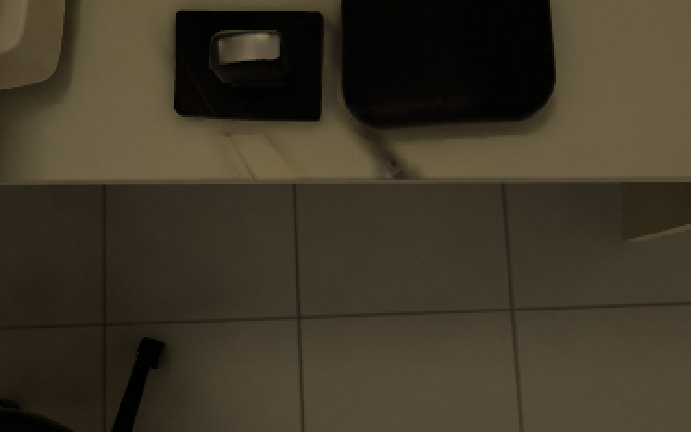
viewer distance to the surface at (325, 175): 77.4 centimeters
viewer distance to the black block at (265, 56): 70.0 centimeters
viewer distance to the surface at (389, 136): 77.4 centimeters
